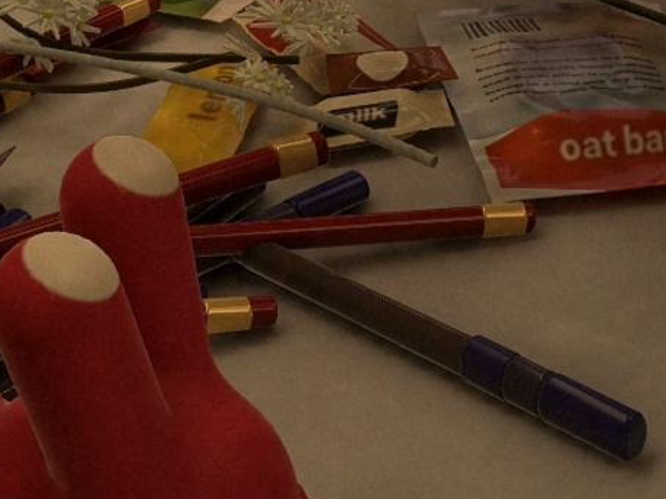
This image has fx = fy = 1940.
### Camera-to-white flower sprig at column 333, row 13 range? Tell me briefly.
54.8 cm from the camera.

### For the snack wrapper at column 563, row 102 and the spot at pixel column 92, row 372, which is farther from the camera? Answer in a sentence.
The more distant is the snack wrapper at column 563, row 102.

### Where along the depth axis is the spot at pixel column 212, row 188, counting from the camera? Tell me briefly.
Roughly 49.6 cm.

